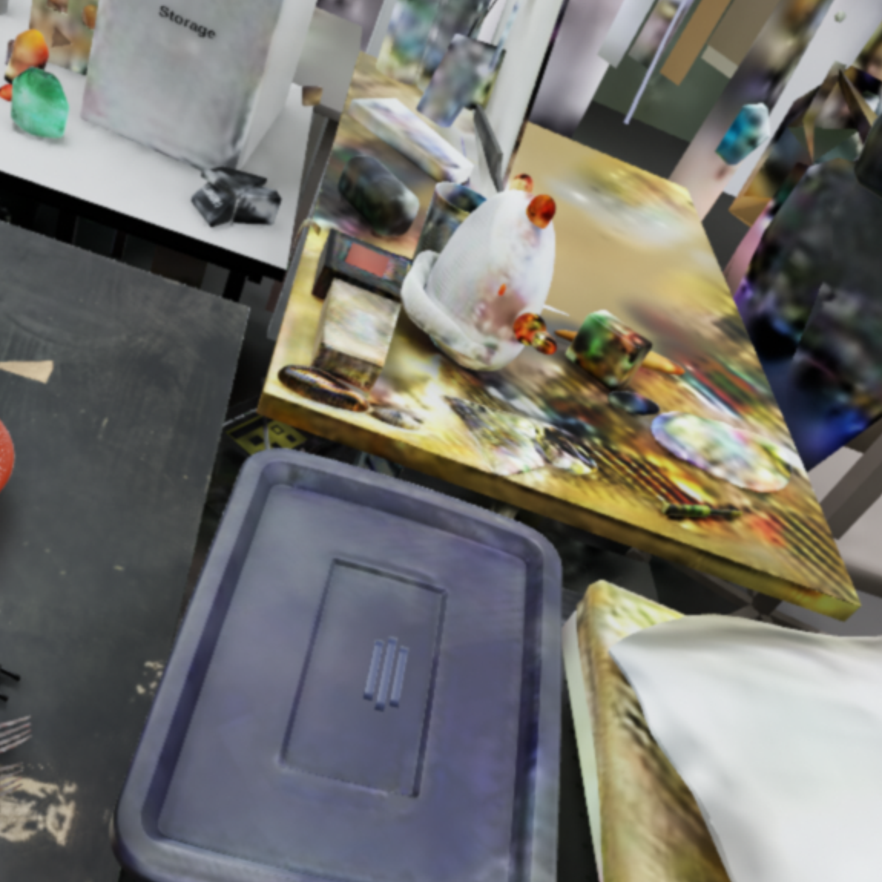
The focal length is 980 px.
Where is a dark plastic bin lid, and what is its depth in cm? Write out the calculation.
Location: (416, 783)
Endpoints: (165, 662), (559, 785)
Apparent size = sqrt((559 - 165)^2 + (785 - 662)^2) = 413 px
Real size ≈ 26.1 cm
Depth = focal length * real size / apparent size = 980 * 26.1 / 413 = 61.9 cm
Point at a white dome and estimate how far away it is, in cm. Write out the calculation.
Location: (500, 264)
Endpoints: (435, 344), (555, 248)
Apparent size = sqrt((555 - 435)^2 + (344 - 248)^2) = 154 px
Real size ≈ 17.5 cm
Depth = focal length * real size / apparent size = 980 * 17.5 / 154 = 111.4 cm
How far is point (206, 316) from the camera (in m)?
1.141
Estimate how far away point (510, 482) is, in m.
1.090
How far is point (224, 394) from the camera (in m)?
1.047
